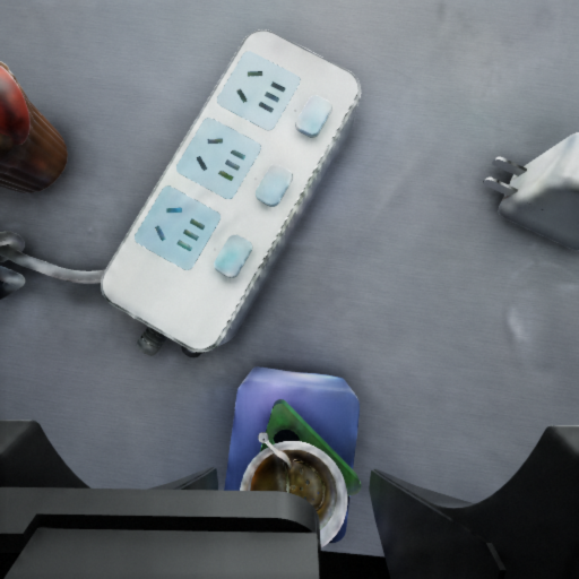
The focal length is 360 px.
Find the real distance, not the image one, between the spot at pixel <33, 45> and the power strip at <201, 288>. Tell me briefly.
Best guess: 20.1 centimeters.
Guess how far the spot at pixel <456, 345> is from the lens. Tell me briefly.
20.7 centimeters, roughly.
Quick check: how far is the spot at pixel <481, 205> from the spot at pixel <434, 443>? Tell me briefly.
Looks like 14.2 centimeters.
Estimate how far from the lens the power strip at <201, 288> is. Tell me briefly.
Roughly 18.0 centimeters.
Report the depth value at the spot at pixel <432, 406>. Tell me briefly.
The depth is 20.5 centimeters.
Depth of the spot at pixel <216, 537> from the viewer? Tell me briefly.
3.6 centimeters from the camera.
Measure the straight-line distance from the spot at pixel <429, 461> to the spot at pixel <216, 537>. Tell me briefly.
roughly 20.1 centimeters
